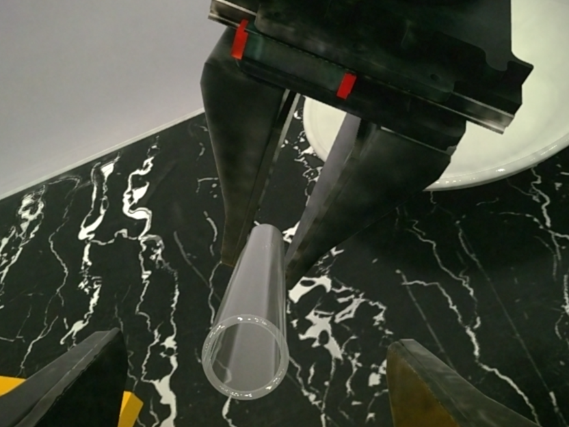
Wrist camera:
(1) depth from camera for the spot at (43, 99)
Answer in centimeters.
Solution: approx. 61.0 centimeters
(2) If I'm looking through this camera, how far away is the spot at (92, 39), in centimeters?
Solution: approx. 58.2 centimeters
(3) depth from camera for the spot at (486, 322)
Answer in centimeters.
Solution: approx. 33.7 centimeters
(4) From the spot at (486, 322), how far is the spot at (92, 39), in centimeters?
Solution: approx. 42.4 centimeters
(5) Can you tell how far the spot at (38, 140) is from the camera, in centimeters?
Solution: approx. 63.6 centimeters
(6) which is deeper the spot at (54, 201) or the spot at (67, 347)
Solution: the spot at (54, 201)
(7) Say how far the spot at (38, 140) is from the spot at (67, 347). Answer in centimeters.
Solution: approx. 26.9 centimeters
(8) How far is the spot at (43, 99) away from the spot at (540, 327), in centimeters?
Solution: approx. 48.1 centimeters
